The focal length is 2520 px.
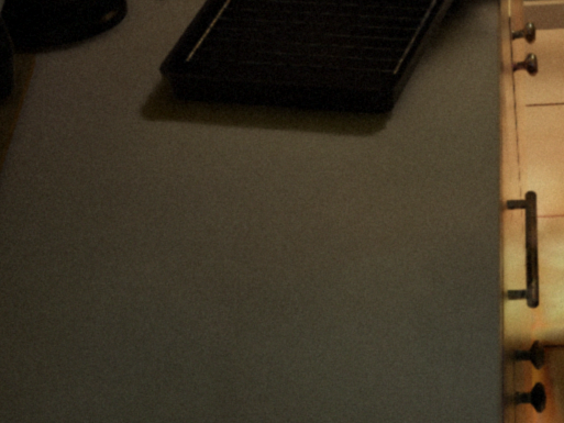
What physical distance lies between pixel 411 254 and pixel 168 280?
0.710 feet

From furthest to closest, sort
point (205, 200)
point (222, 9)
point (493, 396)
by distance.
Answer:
point (222, 9) > point (205, 200) > point (493, 396)

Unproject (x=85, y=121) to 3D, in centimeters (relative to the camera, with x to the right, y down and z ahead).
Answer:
(-19.5, -8.9, 248.8)

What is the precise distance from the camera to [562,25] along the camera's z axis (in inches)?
177.28

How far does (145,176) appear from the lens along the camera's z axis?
7.826ft

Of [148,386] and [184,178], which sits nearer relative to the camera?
[148,386]

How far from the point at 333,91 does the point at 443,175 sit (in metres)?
0.168

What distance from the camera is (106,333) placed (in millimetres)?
2167

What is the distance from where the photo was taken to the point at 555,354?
366.3 centimetres

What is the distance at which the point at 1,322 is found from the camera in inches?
86.54

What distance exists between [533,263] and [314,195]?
24.9 centimetres

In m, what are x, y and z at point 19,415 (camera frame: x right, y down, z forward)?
(-0.217, 0.169, 2.077)

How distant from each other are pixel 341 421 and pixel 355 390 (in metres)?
0.042

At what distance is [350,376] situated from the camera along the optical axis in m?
2.076

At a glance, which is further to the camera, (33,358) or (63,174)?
(63,174)

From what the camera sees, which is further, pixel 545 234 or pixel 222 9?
pixel 545 234

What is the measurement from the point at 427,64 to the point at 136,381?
0.572m

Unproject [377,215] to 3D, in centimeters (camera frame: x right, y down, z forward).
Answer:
(8.7, 0.4, 228.3)

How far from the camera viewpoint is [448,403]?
203.0 cm

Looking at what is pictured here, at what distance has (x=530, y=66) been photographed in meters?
3.098

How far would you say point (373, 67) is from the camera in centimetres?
251.6

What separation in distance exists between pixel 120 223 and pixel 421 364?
0.374 metres

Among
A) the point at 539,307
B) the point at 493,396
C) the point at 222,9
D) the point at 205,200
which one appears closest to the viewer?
the point at 493,396
